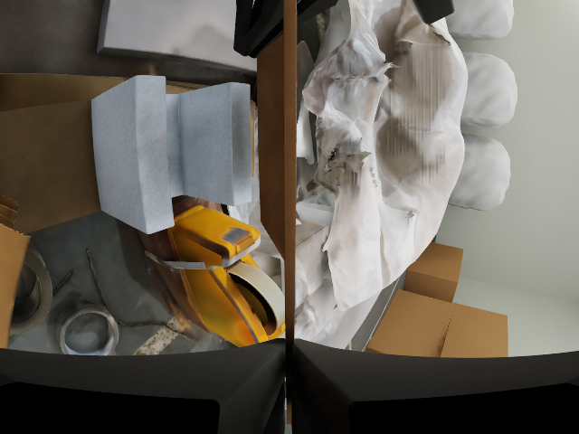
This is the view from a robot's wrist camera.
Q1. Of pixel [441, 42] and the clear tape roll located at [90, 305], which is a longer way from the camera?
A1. pixel [441, 42]

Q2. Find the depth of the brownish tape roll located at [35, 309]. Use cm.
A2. 21 centimetres

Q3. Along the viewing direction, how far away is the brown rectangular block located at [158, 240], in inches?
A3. 13 inches

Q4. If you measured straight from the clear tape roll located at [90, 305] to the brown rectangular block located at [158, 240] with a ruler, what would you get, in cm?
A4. 13 centimetres

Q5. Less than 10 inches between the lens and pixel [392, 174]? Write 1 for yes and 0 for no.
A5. 0

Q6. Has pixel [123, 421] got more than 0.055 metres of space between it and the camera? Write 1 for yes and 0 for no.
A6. 0

